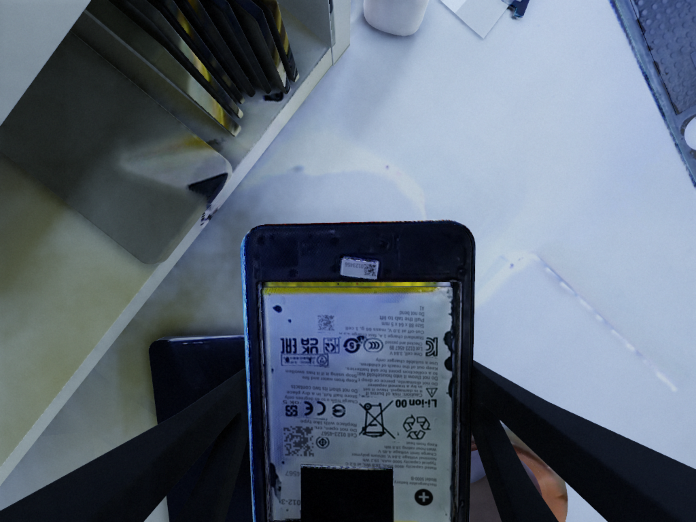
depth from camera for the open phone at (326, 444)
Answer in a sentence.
The open phone at (326, 444) appears at a camera distance of 101 mm.
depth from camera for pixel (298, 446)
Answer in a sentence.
Pixel (298, 446) appears at a camera distance of 101 mm.
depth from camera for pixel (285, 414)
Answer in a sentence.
Pixel (285, 414) appears at a camera distance of 101 mm.
